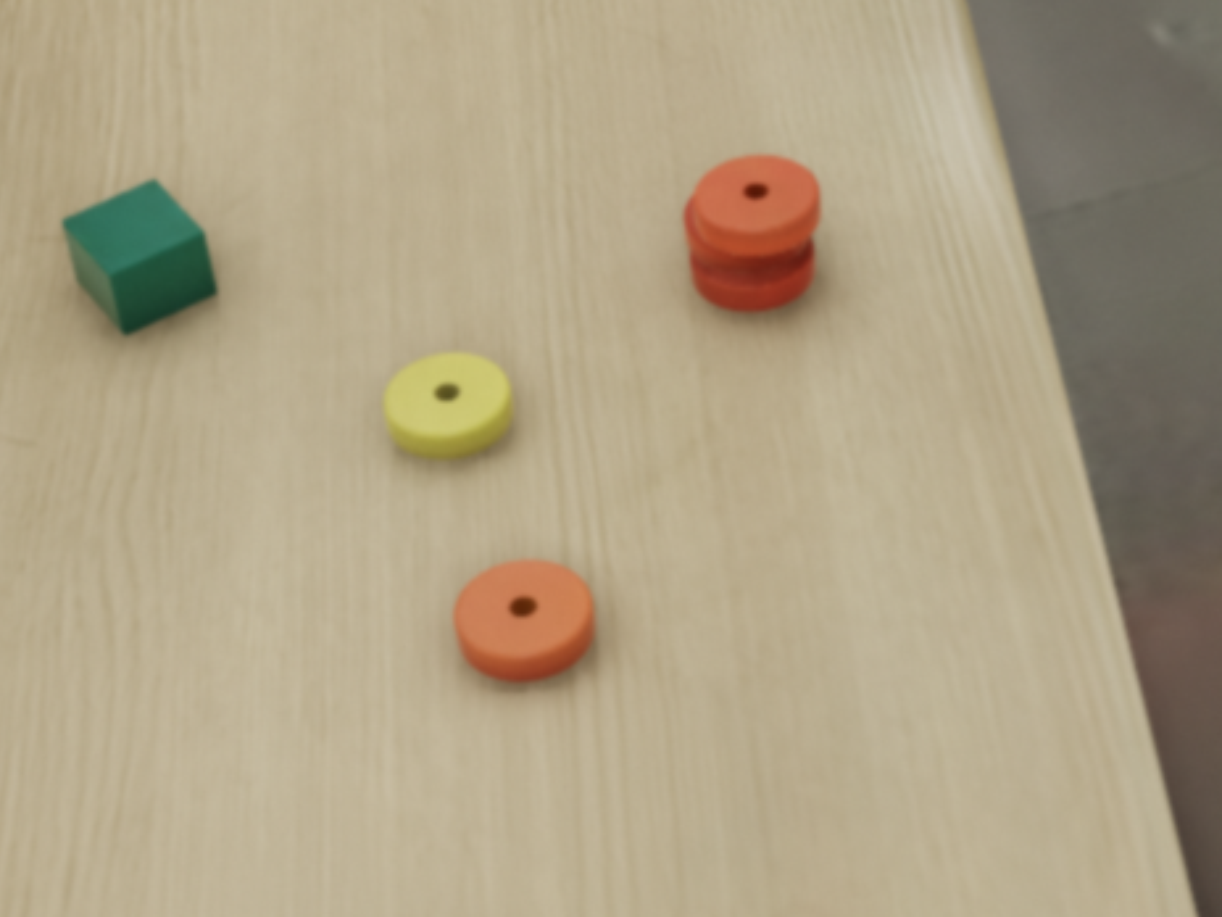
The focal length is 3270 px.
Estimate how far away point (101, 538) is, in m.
0.911
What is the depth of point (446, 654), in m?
0.860
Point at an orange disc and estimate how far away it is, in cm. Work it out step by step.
Location: (541, 631)
Endpoints: (453, 620), (595, 620)
Span in pixels = 595 - 453 = 142 px
Real span ≈ 3.7 cm
Depth = focal length × real span / span in pixels = 3270 × 3.7 / 142 = 85.2 cm
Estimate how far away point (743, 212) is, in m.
0.938
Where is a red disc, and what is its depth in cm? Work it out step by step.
Location: (743, 191)
Endpoints: (692, 205), (821, 205)
Span in pixels = 821 - 692 = 129 px
Real span ≈ 3.7 cm
Depth = focal length × real span / span in pixels = 3270 × 3.7 / 129 = 93.8 cm
